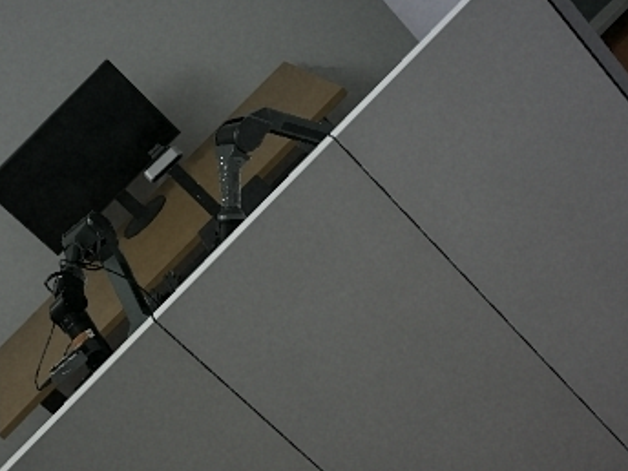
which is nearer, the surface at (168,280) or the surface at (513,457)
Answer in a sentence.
The surface at (513,457) is closer.
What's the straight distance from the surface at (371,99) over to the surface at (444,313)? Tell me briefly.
Straight line: 1.3 ft.
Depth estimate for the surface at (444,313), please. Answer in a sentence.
The surface at (444,313) sits about 6.7 ft away.
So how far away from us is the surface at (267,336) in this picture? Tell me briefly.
6.4 ft, roughly.
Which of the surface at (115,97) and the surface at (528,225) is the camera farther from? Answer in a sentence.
The farther one is the surface at (115,97).
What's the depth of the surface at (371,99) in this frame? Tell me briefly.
6.3 ft, roughly.
